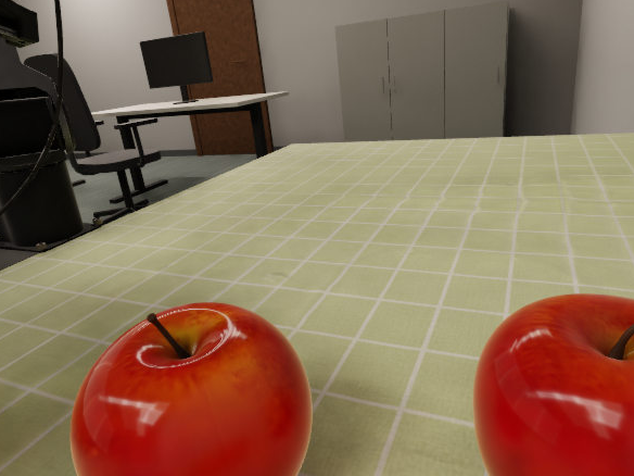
Query: how far the red apple at 233,411 from the spot at pixel 316,416
Result: About 8.9cm
Query: How far back from the lens is the red apple at 233,411?
Result: About 12.9cm
Query: How far is the spot at pixel 125,390 from where the picture was taken?
Result: About 12.9cm
Query: Looking at this photo, would you say the spot at pixel 516,224 is nearer to the camera than the spot at pixel 277,405?
Result: No
Query: Tell me the distance between the camera and the spot at pixel 316,416.
Result: About 20.8cm
